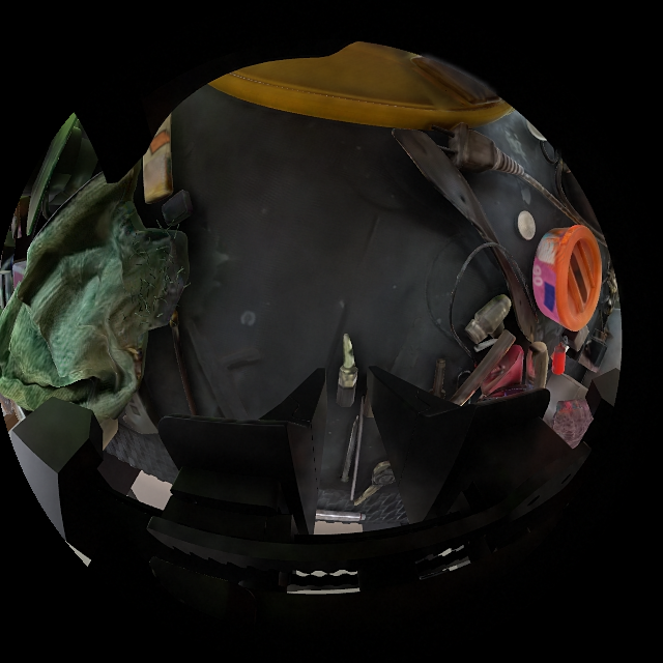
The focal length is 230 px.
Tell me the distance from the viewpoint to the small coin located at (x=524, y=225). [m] Roughly 0.100 m.
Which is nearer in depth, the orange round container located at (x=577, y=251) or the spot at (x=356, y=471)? That's the orange round container located at (x=577, y=251).
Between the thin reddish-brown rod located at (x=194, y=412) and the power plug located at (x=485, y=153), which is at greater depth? the thin reddish-brown rod
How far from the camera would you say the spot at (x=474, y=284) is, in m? Roughly 0.115 m.
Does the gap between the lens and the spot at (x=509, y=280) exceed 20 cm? no
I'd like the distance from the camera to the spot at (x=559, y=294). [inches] Roughly 3.5 in from the viewpoint.
